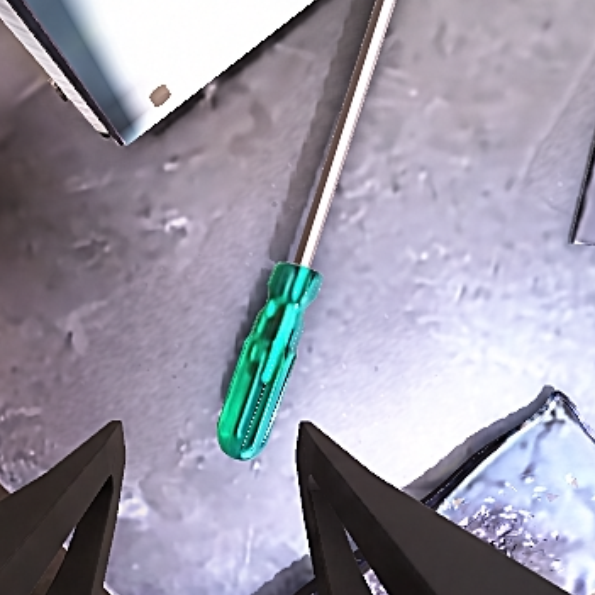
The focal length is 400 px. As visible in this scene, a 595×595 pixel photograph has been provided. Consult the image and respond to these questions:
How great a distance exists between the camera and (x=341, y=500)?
79 mm

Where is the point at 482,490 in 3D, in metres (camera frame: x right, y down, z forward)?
(0.089, 0.103, 0.226)

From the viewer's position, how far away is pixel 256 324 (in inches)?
7.13

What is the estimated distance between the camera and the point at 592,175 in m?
0.223

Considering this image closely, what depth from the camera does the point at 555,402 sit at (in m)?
0.229

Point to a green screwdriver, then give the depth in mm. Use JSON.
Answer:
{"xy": [243, 405], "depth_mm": 173}

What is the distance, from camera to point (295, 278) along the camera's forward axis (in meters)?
0.176

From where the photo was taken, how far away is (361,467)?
0.277 ft

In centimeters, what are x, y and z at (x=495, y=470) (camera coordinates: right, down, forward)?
(9.5, 9.2, 22.7)

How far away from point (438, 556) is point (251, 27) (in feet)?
0.571

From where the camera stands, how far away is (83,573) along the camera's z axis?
0.249 feet

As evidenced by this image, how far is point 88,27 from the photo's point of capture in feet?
0.297
